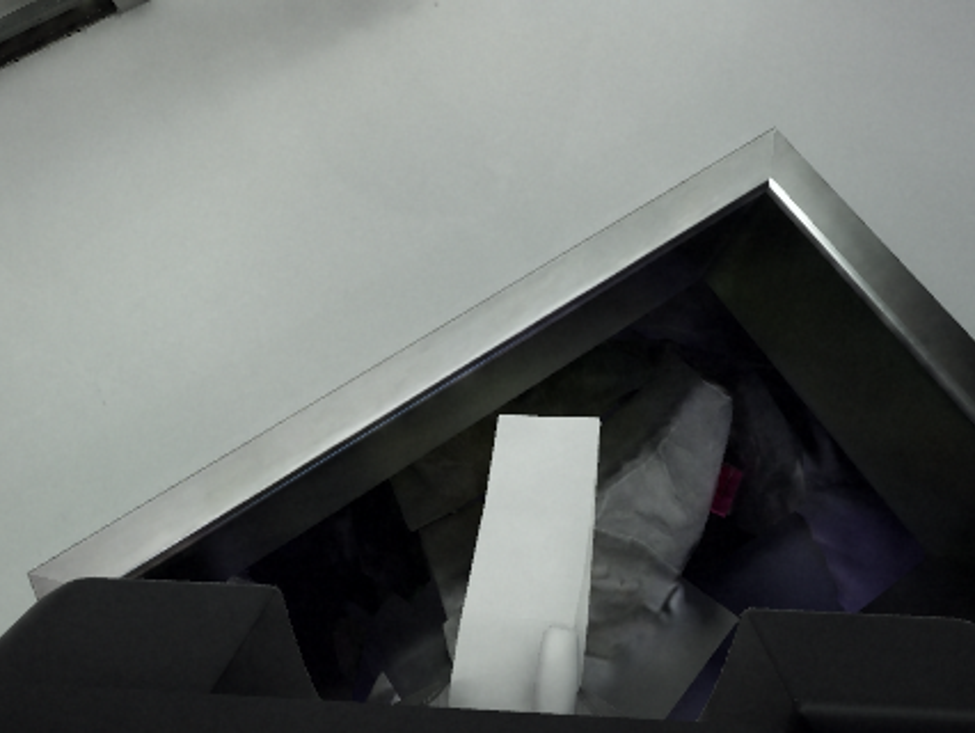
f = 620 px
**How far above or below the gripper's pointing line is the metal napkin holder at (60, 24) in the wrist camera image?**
165 mm up

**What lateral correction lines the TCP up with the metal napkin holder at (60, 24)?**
183 mm left

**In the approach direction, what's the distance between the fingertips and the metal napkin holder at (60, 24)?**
Around 157 mm

